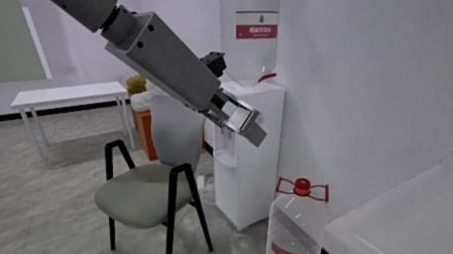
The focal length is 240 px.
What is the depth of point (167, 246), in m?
1.045
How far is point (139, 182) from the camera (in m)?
1.171
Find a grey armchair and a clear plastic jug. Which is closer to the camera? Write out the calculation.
Grey armchair: pixel (182, 132), depth ≈ 127.0 cm
Clear plastic jug: pixel (291, 251), depth ≈ 112.6 cm
Comparison: 112.6 < 127.0
Closer to the camera: clear plastic jug
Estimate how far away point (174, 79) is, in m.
0.234
